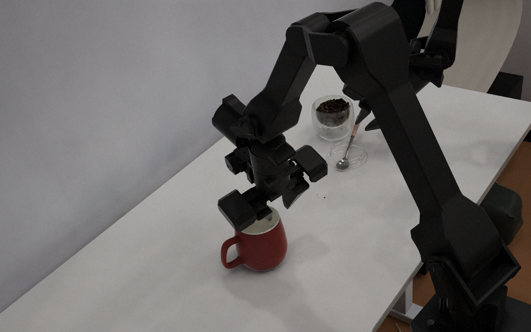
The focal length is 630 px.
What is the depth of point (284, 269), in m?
1.10
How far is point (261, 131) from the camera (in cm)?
86.7
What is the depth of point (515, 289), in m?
1.95
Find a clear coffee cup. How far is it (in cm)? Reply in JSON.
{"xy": [330, 121], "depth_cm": 136.3}
